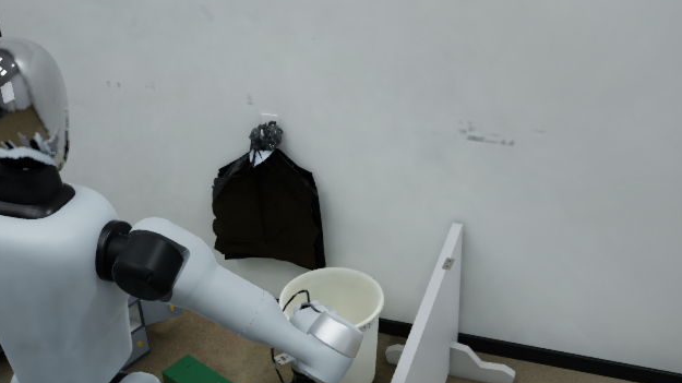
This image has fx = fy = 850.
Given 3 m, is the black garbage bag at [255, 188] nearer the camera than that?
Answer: yes
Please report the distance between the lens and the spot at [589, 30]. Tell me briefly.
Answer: Depth: 1.8 m.
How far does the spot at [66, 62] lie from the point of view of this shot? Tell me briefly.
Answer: About 2.3 m.
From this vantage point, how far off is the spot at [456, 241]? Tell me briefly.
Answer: 2.1 m or so.
